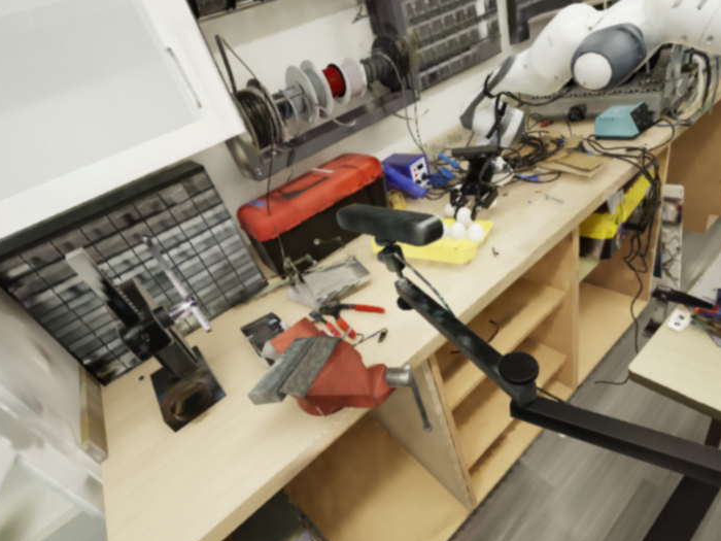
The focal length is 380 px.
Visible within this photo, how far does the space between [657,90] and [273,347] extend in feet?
4.81

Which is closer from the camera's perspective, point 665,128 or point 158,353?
point 158,353

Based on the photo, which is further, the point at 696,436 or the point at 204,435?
the point at 696,436

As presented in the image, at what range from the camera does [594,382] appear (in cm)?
158.5

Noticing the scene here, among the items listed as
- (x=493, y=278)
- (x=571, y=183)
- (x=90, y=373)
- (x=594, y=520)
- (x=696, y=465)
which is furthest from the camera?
(x=594, y=520)

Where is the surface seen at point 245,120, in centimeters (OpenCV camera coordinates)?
(-30.6, -40.6, 104.6)

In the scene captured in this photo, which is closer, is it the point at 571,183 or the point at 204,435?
the point at 204,435

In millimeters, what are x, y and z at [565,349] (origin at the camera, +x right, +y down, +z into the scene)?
(749, 286, 1359)

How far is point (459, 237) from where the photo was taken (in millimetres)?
1023

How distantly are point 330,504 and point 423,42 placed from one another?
1730 mm

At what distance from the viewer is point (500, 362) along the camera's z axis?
34.1 centimetres

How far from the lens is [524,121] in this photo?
1025 mm

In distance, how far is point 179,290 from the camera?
0.76m

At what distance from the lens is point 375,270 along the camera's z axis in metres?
1.08

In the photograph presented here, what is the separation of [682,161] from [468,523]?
6.891 feet

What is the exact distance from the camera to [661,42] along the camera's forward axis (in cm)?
60.4

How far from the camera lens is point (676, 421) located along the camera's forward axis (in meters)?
1.36

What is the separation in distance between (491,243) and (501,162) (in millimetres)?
256

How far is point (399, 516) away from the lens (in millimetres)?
1283

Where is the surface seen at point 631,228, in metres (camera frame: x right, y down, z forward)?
(0.905, -0.141, 1.240)

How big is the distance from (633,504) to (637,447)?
1.29 meters

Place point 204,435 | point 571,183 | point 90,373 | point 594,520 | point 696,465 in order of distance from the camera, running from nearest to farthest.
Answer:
point 696,465 < point 204,435 < point 90,373 < point 571,183 < point 594,520

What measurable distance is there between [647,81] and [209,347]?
1.63m
